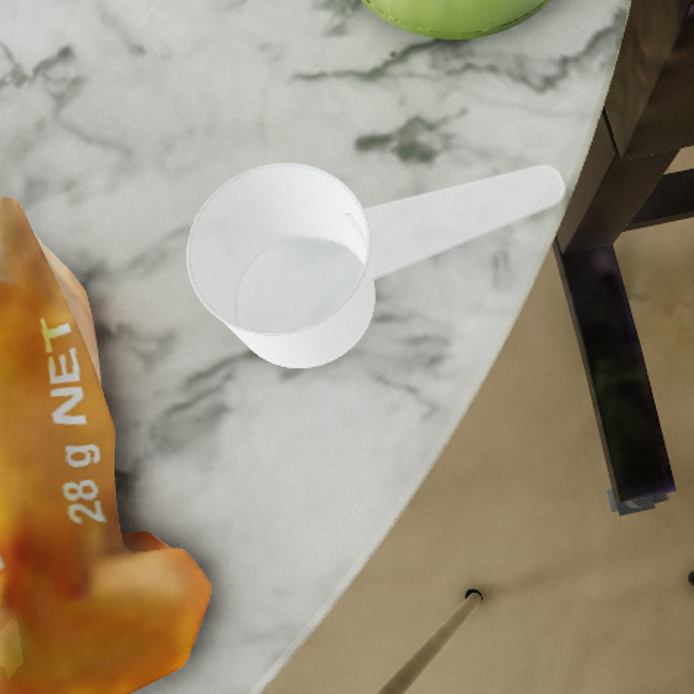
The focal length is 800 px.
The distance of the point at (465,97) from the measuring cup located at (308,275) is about 79 millimeters.
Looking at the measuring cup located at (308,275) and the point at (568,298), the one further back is the point at (568,298).
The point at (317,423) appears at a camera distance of 241 millimeters.
